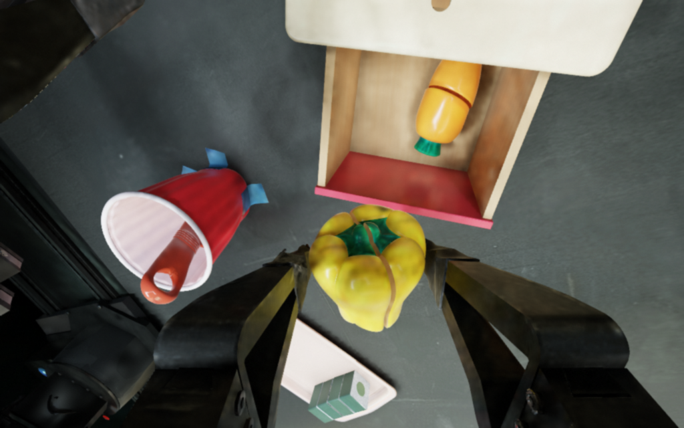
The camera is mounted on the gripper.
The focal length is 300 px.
The green block near (x=339, y=406) is at a depth of 0.433 meters.
Depth comparison of the orange-red utensil near (x=180, y=253) and the yellow toy bell pepper near (x=335, y=258): the farther is the orange-red utensil.
Between the orange-red utensil near (x=180, y=253) and the green block near (x=339, y=406), the distance is 0.348 meters.
Pixel (x=249, y=364) is at a depth of 0.104 meters.
A string stretched from the yellow toy bell pepper near (x=335, y=258) to pixel (x=516, y=400) would measure 0.072 meters.
